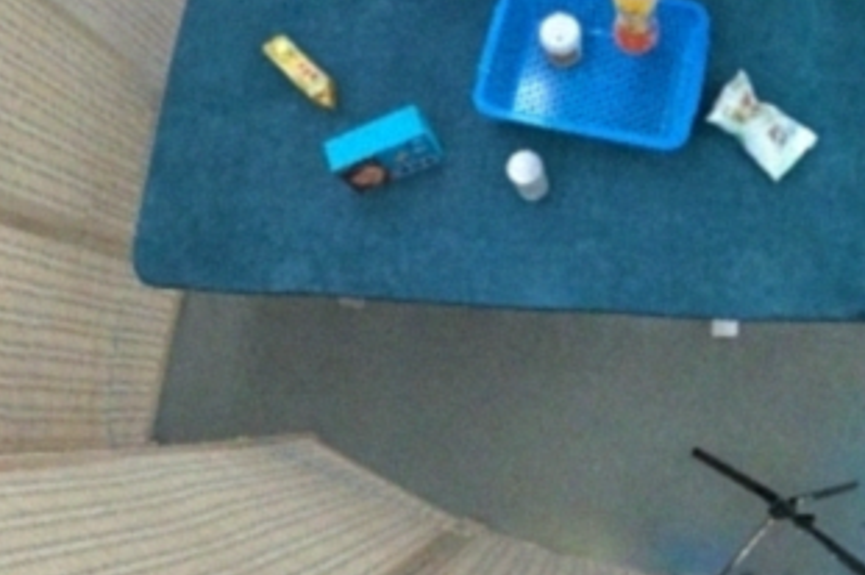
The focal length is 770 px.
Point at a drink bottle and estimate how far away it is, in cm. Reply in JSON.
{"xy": [643, 1], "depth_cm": 100.9}
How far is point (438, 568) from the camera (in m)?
1.366
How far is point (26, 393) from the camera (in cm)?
149.6
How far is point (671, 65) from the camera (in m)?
1.295
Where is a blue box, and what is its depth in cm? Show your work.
Position in the image: (413, 145)
Edges: (331, 171), (432, 130)
Span in the image = √((432 - 331)² + (171 - 130)²) = 109 px
Physical span ≈ 17.7 cm
Distance from the camera = focal length × physical span / span in the image = 770 × 17.7 / 109 = 125.0 cm
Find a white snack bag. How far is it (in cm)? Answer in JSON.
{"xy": [755, 118], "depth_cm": 119.8}
